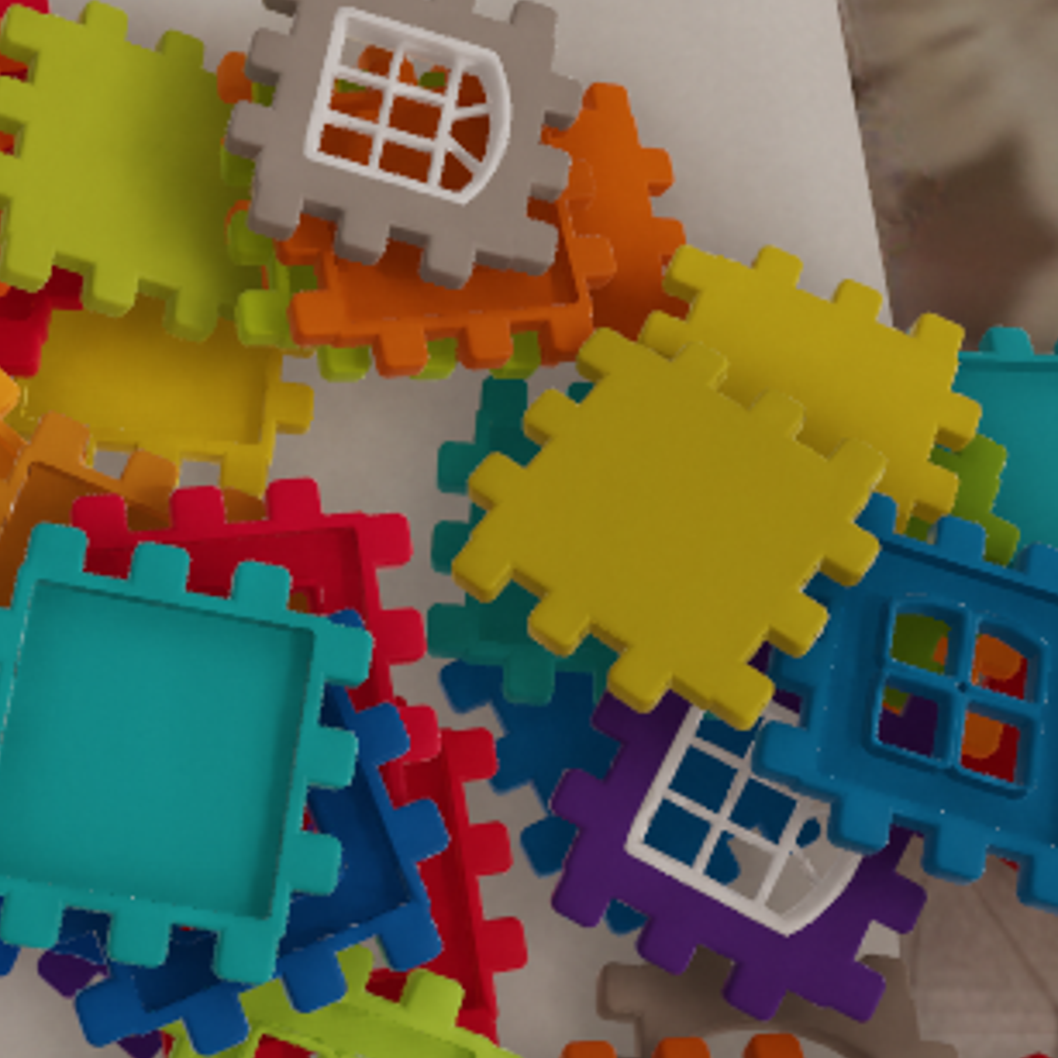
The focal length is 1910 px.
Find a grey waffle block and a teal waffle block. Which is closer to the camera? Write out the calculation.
Grey waffle block: pixel (494, 218), depth: about 30.6 cm
Teal waffle block: pixel (146, 697), depth: about 26.0 cm
Compare the depths: 26.0 < 30.6
Closer to the camera: teal waffle block
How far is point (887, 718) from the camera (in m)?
0.286
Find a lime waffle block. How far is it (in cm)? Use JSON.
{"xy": [129, 218], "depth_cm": 31.0}
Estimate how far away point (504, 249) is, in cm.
30.4
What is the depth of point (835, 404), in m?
0.307
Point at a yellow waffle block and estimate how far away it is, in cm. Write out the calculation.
Location: (622, 515)
Opposite edges: (524, 418), (823, 627)
Apparent size = sqrt((823 - 524)^2 + (627 - 418)^2) = 365 px
Physical size: about 5.5 cm
Depth = focal length * physical size / apparent size = 1910 * 5.5 / 365 = 28.8 cm
